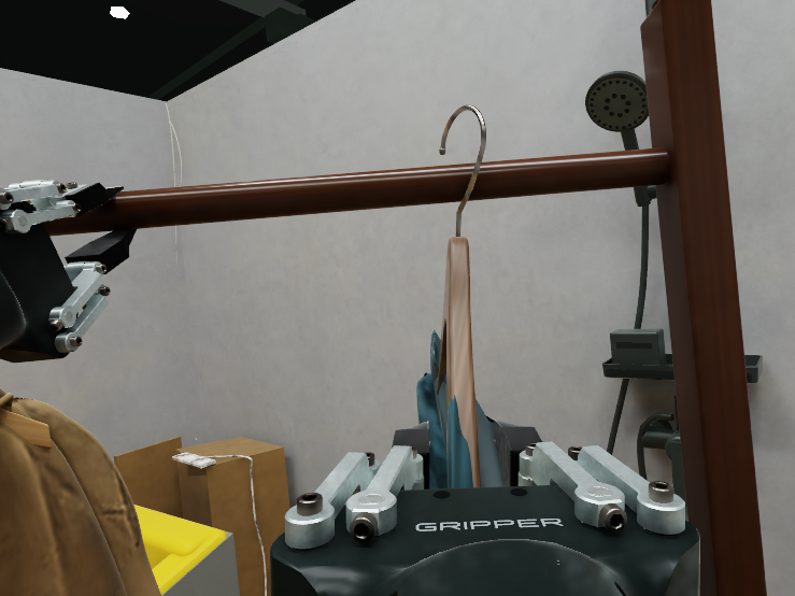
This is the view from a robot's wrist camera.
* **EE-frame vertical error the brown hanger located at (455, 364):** Up: 23 millimetres.
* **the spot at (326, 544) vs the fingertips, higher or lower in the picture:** Lower.
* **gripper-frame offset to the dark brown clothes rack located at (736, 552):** Right: 187 millimetres / down: 115 millimetres / forward: 93 millimetres.
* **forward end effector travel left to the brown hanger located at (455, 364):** 29 millimetres.
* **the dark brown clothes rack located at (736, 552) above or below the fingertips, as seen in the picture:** Below.
